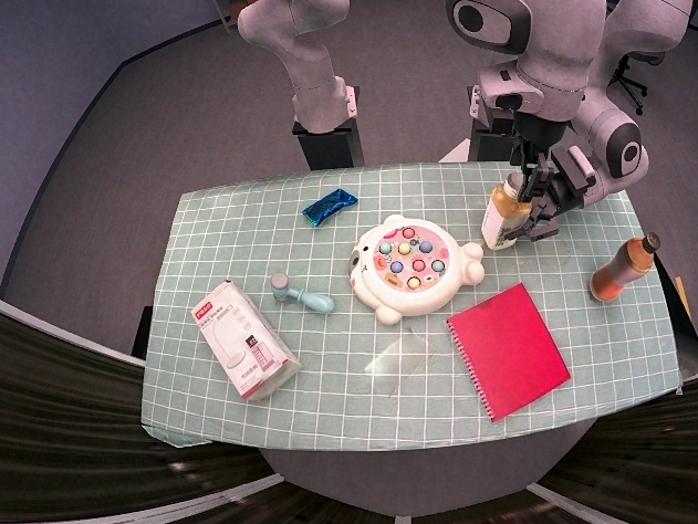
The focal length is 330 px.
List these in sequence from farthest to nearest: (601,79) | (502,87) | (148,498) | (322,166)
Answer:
(322,166)
(148,498)
(601,79)
(502,87)

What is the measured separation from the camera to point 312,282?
0.675 m

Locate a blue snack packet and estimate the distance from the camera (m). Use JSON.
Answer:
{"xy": [339, 202], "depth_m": 0.726}

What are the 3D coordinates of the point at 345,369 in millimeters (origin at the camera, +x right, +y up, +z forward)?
(-6, -196, 586)

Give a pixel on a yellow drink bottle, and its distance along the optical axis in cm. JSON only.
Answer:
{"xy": [503, 212], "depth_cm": 51.3}

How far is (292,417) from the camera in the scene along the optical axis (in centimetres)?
55.9

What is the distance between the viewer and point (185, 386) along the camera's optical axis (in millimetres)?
617

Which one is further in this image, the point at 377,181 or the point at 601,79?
the point at 377,181

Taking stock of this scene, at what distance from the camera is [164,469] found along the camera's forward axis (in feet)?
2.055

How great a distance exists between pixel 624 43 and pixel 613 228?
43.2cm

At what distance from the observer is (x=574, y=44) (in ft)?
0.725

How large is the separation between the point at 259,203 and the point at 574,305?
2.446 ft

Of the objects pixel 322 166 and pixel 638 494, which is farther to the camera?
pixel 322 166

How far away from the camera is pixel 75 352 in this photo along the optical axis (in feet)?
2.054

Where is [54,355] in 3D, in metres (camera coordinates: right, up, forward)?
(-0.686, -0.218, 0.543)

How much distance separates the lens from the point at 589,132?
44.0 centimetres

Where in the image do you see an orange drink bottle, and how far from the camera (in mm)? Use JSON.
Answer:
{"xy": [620, 275], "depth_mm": 447}

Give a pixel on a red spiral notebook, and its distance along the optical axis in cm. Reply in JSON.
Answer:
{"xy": [513, 346], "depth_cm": 53.6}

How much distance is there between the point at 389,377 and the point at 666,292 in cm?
149.9

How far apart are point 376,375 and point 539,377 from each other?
11.66 inches

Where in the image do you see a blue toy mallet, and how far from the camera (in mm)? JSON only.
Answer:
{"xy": [280, 291], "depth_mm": 619}

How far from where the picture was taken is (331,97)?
787 mm
